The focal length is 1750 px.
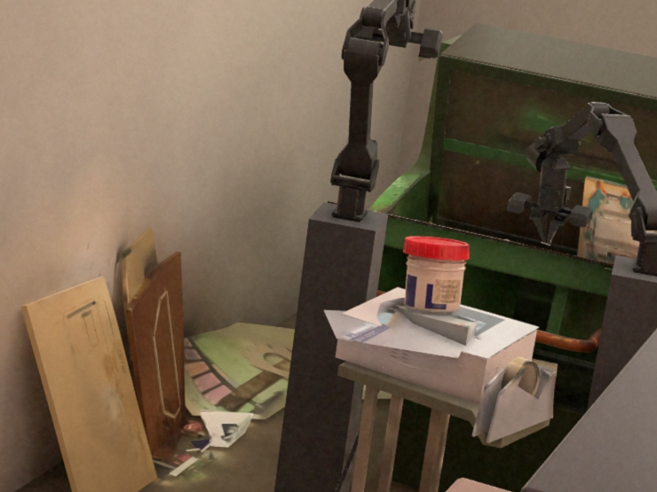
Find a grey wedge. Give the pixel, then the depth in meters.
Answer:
(457, 329), 3.210 meters

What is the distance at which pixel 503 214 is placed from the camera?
453.7 centimetres

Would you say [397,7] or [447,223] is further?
[447,223]

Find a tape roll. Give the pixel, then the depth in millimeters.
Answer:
(514, 364), 3047 millimeters

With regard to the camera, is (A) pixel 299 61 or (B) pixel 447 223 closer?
(B) pixel 447 223

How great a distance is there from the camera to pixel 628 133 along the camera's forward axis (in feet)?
11.959

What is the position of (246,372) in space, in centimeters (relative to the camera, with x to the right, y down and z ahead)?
(-23.5, 36.3, 501.1)

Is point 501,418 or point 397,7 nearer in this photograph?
point 501,418

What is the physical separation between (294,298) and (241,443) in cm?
108.2

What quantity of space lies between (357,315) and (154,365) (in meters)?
1.388

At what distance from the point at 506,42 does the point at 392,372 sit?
59.07 inches

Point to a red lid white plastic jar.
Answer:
[434,282]

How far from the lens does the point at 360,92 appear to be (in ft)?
11.438

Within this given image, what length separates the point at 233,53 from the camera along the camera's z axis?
4845 millimetres

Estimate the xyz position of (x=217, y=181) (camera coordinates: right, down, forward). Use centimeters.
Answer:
(-31.2, -18.3, 494.3)

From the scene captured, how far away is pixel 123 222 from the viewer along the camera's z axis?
4469 mm

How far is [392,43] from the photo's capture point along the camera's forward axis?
148.68 inches

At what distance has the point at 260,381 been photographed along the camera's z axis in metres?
5.002

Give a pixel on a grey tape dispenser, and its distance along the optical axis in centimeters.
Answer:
(503, 404), 301.4 centimeters

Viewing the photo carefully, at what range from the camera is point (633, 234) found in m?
3.485

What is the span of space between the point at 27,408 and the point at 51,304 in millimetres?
280
